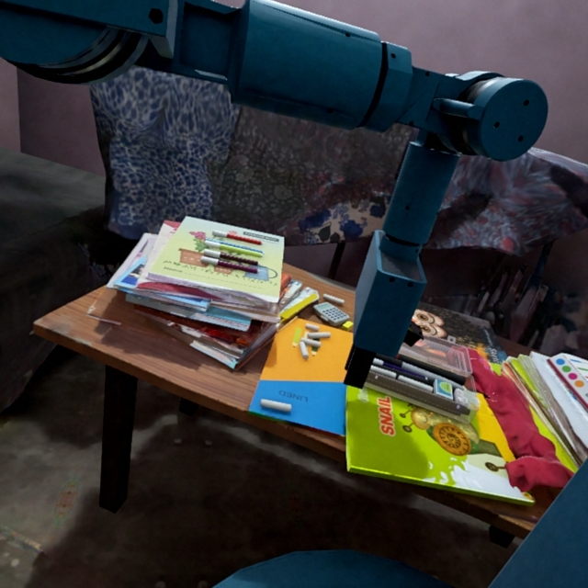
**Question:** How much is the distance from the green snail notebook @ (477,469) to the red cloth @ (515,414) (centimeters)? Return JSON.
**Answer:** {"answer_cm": 13.3}

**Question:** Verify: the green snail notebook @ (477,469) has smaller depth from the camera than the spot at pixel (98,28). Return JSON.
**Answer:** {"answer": false}

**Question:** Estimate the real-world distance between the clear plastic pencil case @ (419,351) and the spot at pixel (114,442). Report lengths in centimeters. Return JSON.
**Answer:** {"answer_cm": 52.5}

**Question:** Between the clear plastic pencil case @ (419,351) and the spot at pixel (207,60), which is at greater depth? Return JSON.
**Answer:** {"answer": "clear plastic pencil case @ (419,351)"}

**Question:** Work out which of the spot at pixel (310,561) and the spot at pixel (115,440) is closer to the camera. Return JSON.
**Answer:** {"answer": "spot at pixel (310,561)"}

